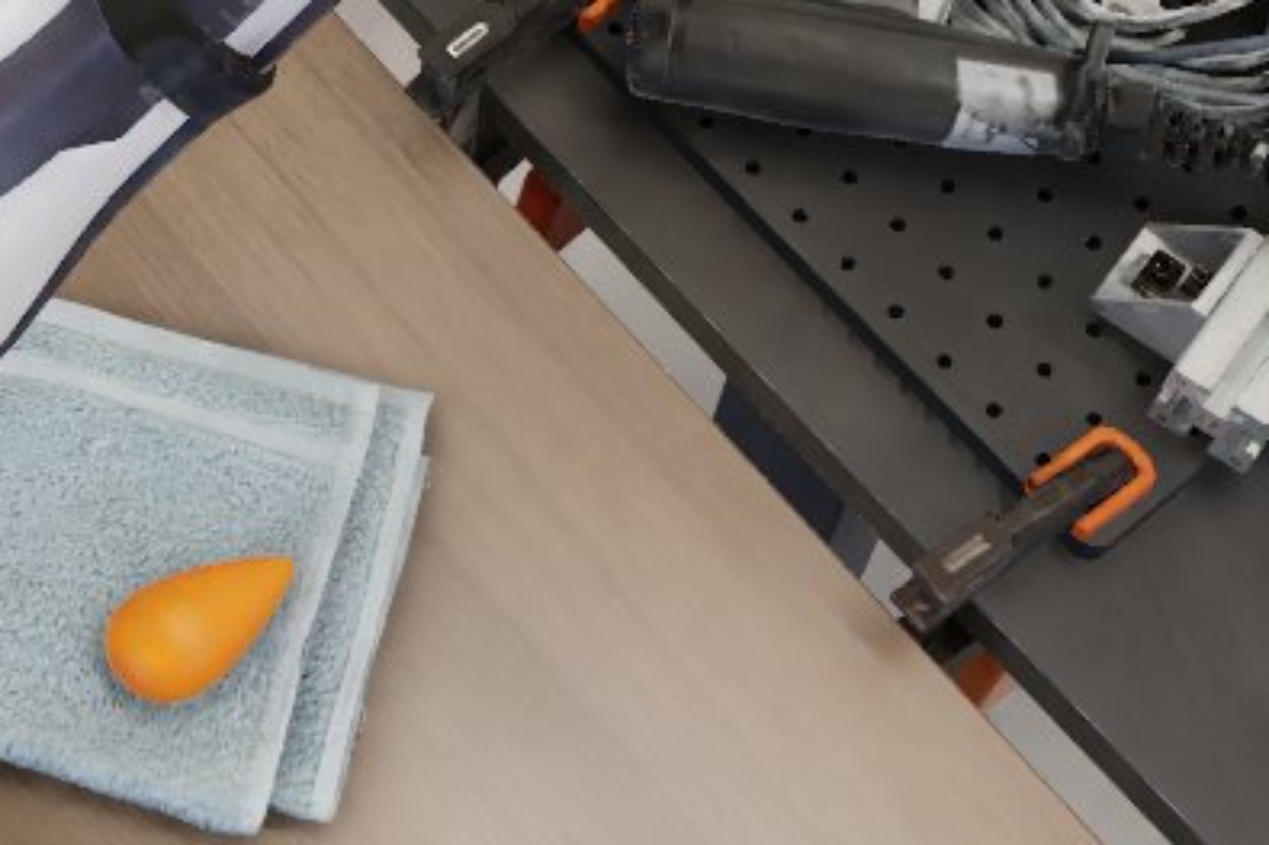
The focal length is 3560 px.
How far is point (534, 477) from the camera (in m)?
1.282
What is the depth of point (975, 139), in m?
1.275
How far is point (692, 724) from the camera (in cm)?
124.8
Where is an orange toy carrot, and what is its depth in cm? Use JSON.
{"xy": [191, 650], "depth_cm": 121.0}
